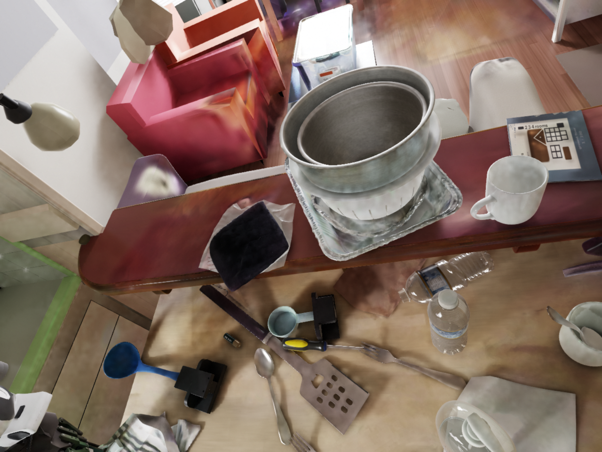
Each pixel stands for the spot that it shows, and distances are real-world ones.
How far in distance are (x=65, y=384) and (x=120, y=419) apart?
0.933 feet

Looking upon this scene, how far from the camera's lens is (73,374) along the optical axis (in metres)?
1.169

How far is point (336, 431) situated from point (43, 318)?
1009 mm

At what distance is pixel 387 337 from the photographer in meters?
0.728

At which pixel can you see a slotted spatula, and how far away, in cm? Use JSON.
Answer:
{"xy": [307, 392], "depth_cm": 71.4}

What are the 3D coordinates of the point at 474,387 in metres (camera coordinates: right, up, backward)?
(0.303, -0.282, -0.616)

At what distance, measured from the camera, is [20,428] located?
578 mm

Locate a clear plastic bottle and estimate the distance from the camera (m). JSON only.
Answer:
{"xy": [448, 328], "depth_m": 0.557}

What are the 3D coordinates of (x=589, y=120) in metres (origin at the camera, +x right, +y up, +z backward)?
(0.555, 0.203, -0.679)

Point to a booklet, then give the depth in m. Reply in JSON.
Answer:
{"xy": [556, 131], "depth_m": 0.685}

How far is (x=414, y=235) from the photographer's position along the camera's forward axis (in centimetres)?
66.1

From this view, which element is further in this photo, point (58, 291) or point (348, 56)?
point (348, 56)

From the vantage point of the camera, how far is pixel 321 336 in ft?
2.448

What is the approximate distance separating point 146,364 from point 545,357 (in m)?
0.862

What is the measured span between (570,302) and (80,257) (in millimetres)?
1143

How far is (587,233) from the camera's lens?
0.583m

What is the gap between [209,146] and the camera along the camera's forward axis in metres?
2.423

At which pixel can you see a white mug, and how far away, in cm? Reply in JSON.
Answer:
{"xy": [521, 176], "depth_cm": 59.7}

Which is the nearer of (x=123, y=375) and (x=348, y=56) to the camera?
(x=123, y=375)

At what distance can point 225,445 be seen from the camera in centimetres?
71.1

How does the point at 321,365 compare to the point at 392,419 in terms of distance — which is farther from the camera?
the point at 321,365
